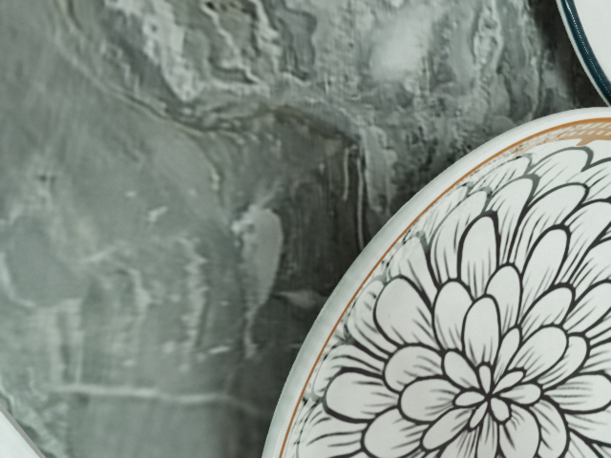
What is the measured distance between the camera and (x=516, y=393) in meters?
0.245

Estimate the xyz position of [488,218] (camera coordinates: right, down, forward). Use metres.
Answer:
(0.055, -0.003, 0.218)

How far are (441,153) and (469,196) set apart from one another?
2.3cm

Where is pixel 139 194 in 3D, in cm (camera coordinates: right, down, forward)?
(-4.0, -0.8, 17.5)

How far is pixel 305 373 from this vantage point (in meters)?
0.159

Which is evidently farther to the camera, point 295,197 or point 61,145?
point 295,197

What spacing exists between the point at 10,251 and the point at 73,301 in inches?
0.75

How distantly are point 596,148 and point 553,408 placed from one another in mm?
100

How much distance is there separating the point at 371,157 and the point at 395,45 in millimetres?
32

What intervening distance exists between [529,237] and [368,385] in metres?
0.072

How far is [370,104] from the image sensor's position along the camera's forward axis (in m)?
0.202

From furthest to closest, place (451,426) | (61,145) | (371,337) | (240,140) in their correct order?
(451,426) → (371,337) → (240,140) → (61,145)

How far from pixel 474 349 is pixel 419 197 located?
3.29 inches

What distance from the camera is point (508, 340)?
238 millimetres

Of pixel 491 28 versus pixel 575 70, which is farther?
pixel 575 70

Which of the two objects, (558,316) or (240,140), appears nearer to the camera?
(240,140)

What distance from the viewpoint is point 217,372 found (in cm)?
19.6

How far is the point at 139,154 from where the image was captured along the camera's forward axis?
6.81 inches

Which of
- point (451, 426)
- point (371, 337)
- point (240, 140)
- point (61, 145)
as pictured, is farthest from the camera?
point (451, 426)

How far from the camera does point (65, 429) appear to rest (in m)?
0.178

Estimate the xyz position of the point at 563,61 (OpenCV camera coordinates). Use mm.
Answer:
(85, -55, 236)

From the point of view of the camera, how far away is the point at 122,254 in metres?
0.176

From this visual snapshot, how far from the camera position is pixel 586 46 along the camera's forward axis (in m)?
0.202
